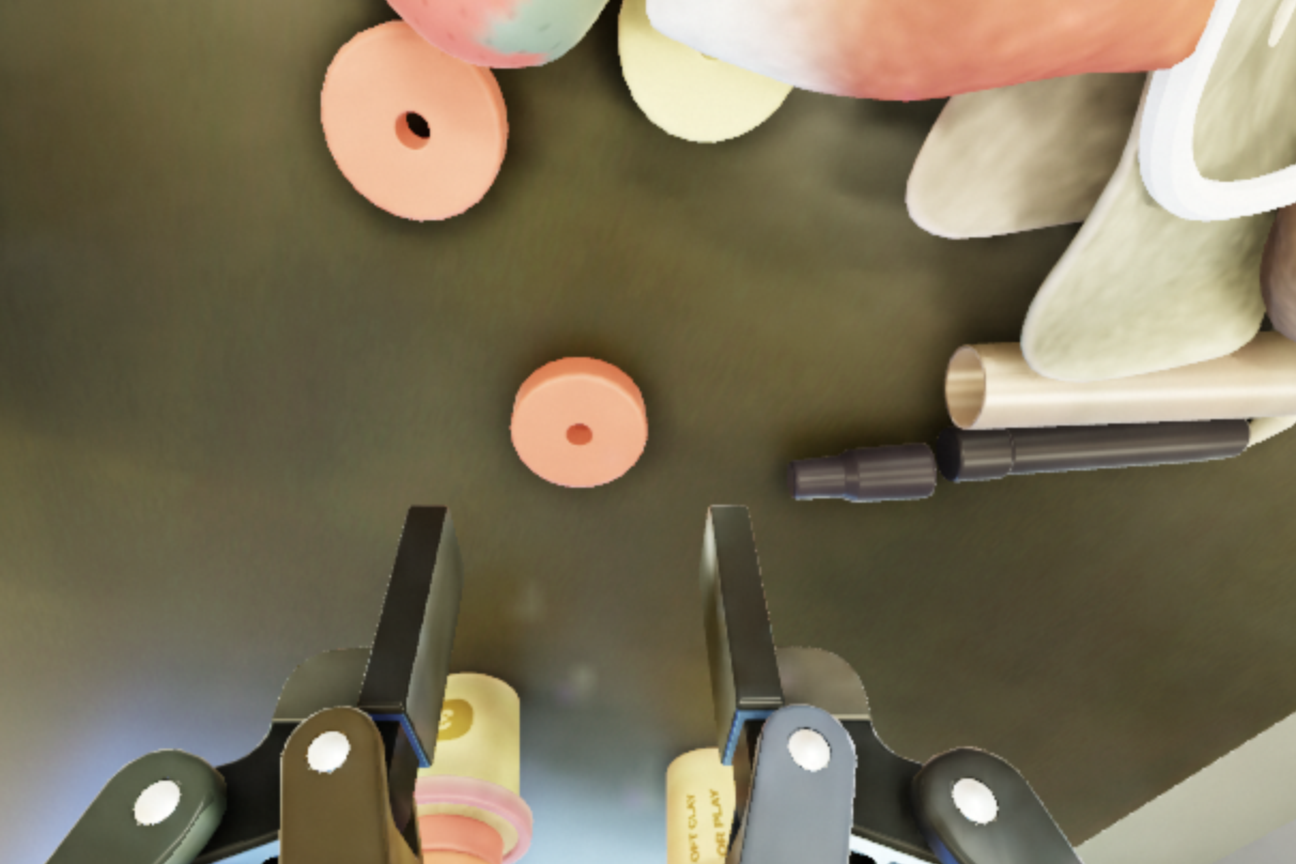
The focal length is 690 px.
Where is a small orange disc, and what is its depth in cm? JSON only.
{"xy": [559, 411], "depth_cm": 18.3}
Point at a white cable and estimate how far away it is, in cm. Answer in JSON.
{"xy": [1162, 174], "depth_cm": 11.6}
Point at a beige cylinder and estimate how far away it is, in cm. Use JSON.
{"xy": [1262, 386], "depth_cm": 16.9}
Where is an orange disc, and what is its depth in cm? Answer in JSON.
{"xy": [368, 73], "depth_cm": 13.6}
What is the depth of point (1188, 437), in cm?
18.7
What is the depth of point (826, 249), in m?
0.169
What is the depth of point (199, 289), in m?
0.174
